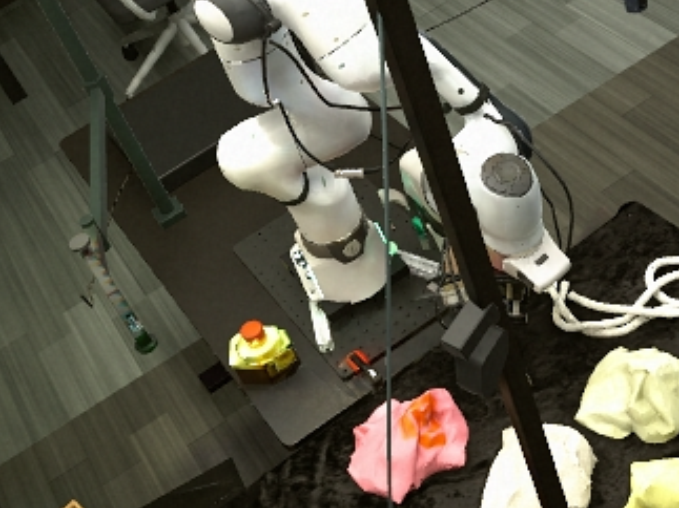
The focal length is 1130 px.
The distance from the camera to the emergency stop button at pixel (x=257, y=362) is 197cm.
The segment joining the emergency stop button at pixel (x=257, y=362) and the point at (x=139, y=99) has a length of 96cm.
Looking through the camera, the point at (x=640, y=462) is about 160cm away.
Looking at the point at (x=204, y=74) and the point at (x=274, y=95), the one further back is the point at (x=204, y=74).
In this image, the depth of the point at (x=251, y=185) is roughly 182cm.
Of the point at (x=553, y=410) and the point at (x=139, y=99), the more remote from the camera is the point at (x=139, y=99).
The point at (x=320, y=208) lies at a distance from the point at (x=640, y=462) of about 65cm.
